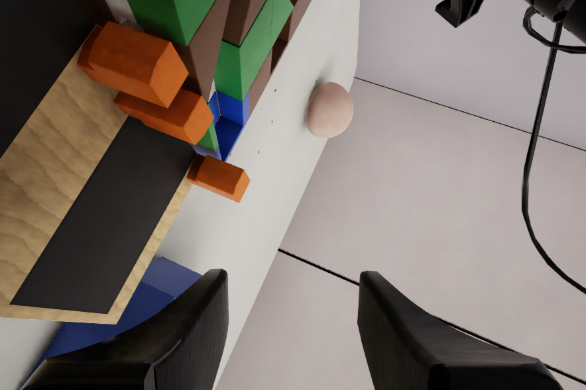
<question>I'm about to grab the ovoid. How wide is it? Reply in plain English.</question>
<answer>Around 5.5 cm across.</answer>
